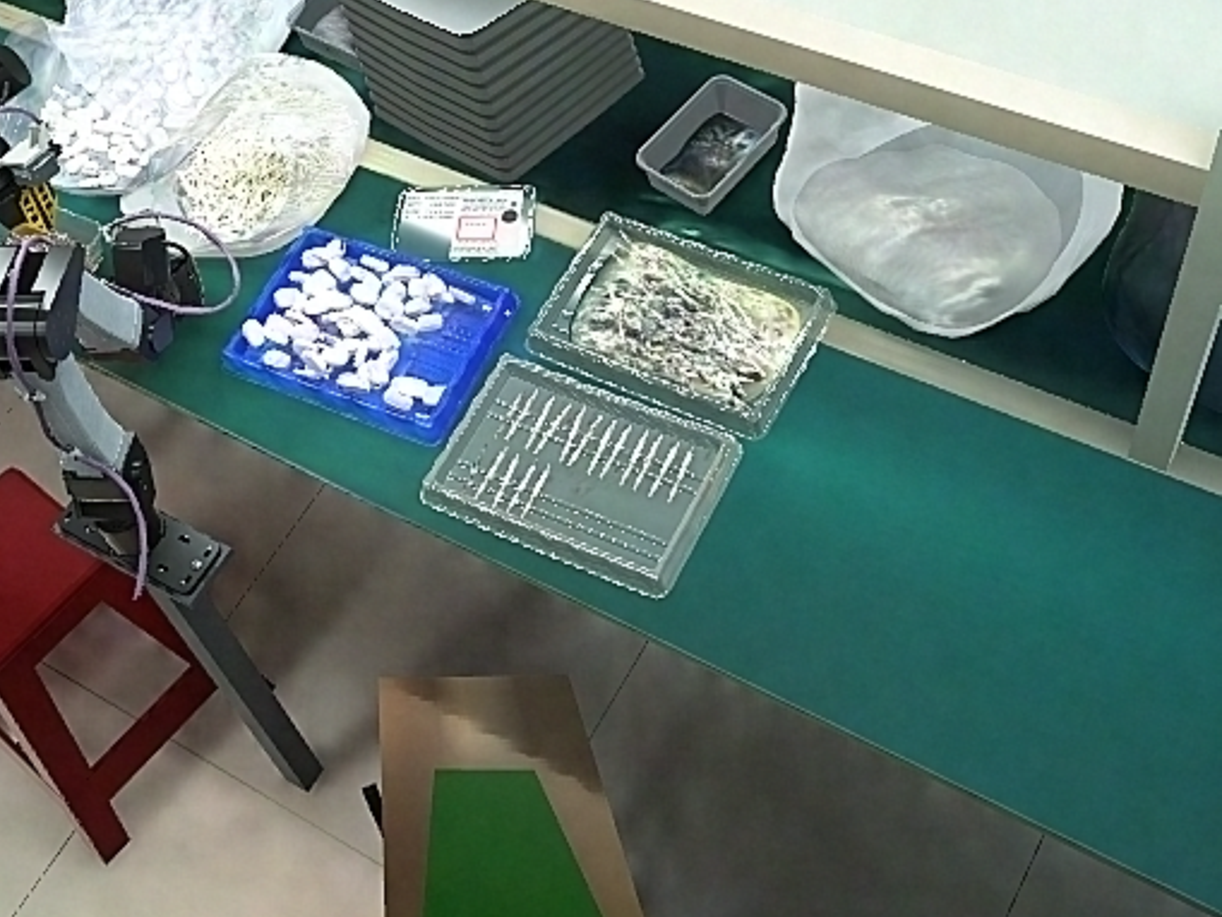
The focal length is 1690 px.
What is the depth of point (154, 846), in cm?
252.1
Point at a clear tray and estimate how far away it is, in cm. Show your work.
Location: (601, 531)
Edge pixels: (461, 422), (708, 523)
Size in pixels = √((708 − 461)² + (523 − 422)²) = 267 px
True size ≈ 30.1 cm
Depth = focal length × true size / size in pixels = 1690 × 30.1 / 267 = 190.5 cm
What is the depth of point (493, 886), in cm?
193.4
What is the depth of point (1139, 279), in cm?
176.2
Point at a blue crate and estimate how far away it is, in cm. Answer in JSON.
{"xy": [457, 361], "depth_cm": 198.9}
